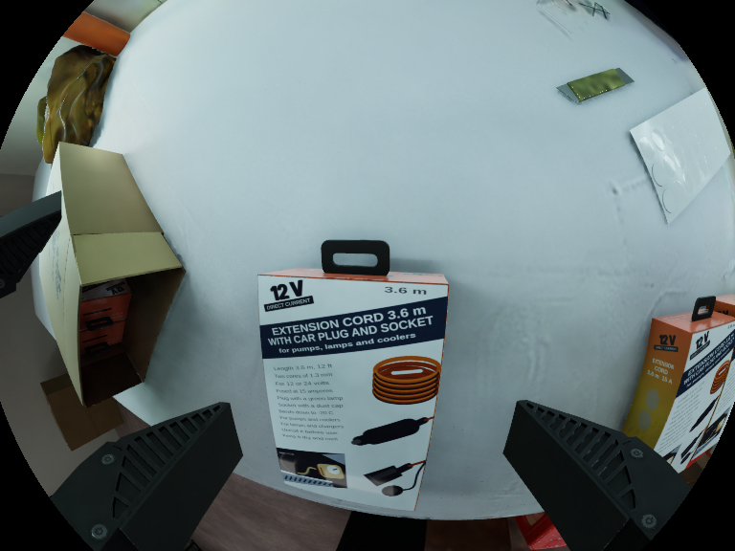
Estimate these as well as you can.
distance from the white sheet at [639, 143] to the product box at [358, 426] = 28.9 cm
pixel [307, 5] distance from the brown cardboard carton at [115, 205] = 27.9 cm
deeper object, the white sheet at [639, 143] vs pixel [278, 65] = Pixel [278, 65]
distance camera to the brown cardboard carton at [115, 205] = 17.9 cm
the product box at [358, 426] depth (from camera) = 13.4 cm
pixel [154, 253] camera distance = 18.9 cm
